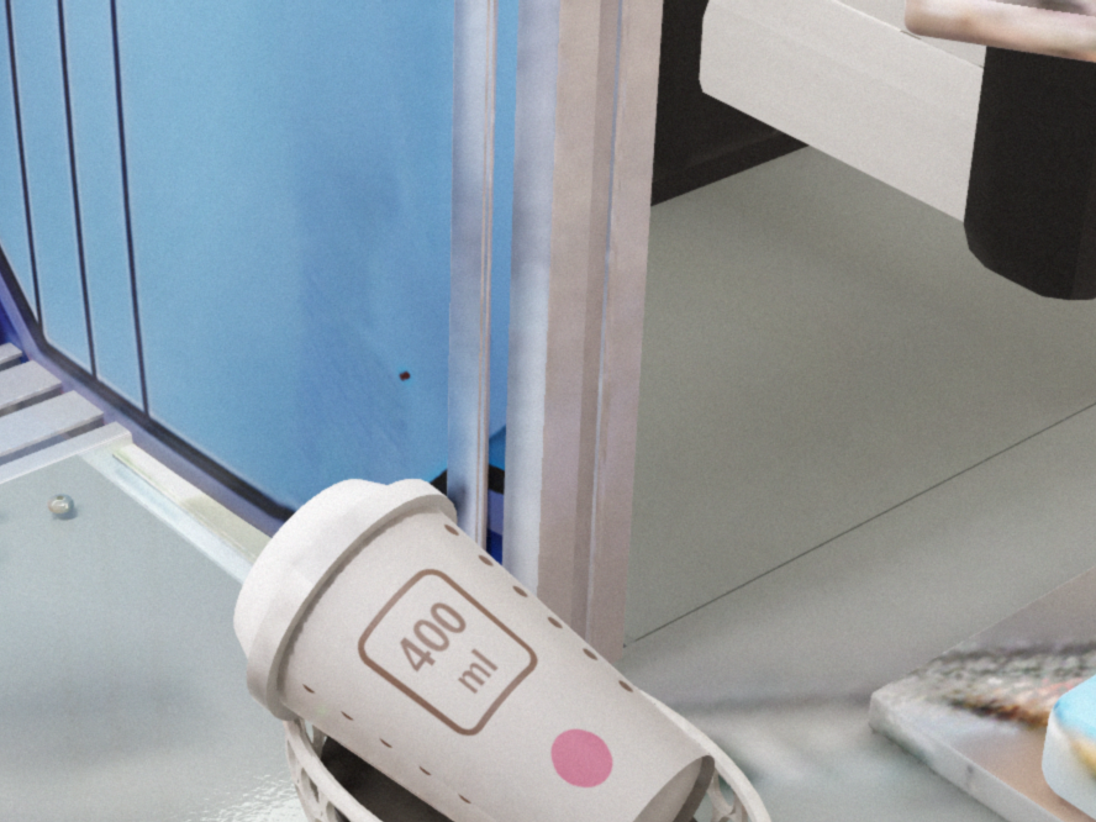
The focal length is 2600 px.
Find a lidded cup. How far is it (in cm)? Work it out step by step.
Pixel: (442, 701)
Edge pixels: (399, 783), (543, 603)
Apparent size = sqrt((543 - 399)**2 + (783 - 603)**2) = 231 px
Real size ~ 6.5 cm
Depth = focal length * real size / apparent size = 2600 * 6.5 / 231 = 73.2 cm
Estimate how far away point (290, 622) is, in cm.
73.2
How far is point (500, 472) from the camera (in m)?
0.850
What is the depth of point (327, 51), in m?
0.826
